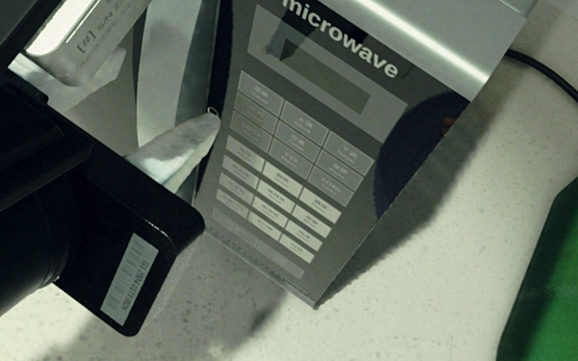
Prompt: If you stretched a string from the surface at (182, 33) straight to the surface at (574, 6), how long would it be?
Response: 47.4 cm

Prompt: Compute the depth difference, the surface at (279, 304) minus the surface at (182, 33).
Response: 20.6 cm

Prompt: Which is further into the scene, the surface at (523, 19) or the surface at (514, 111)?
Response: the surface at (514, 111)

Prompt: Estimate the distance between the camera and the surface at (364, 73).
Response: 24.2 cm

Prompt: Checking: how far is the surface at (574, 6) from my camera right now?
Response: 62.2 cm

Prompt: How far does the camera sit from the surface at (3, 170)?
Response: 17.8 cm

